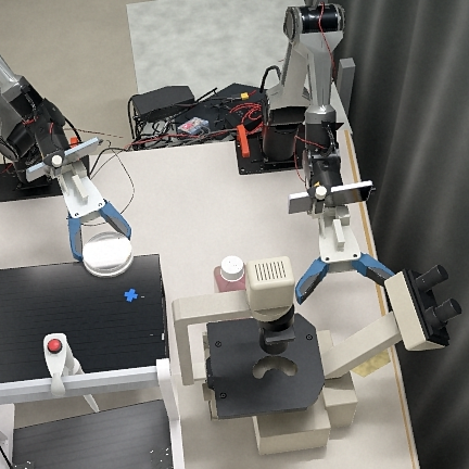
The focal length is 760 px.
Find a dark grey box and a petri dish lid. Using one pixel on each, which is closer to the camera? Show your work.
Dark grey box: pixel (176, 93), depth ≈ 189.4 cm
Petri dish lid: pixel (112, 258), depth ≈ 137.5 cm
Depths: 137.5 < 189.4
Answer: petri dish lid
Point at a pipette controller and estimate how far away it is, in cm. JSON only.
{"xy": [61, 364], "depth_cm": 98.3}
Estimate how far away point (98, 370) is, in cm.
126.6
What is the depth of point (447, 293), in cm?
145.2
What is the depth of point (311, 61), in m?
1.35
